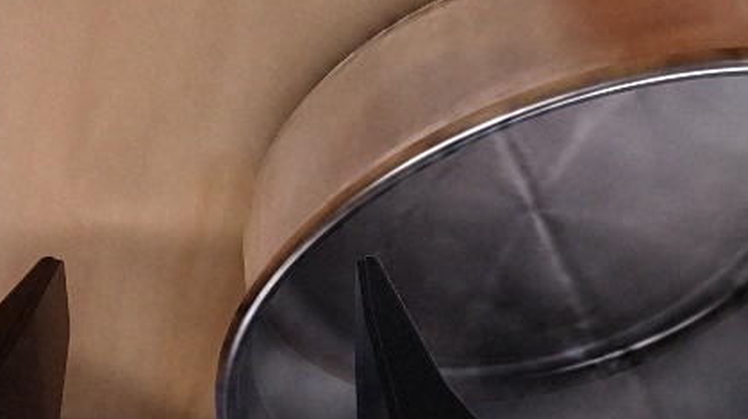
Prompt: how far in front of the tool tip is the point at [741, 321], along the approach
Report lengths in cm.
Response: 2.3 cm

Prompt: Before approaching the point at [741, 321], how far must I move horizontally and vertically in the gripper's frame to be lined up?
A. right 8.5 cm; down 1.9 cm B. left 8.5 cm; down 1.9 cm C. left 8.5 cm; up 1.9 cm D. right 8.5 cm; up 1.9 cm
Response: A

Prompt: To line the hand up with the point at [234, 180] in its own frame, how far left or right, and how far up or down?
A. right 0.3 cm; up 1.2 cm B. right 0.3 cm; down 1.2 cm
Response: A

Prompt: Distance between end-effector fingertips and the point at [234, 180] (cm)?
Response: 1.6 cm

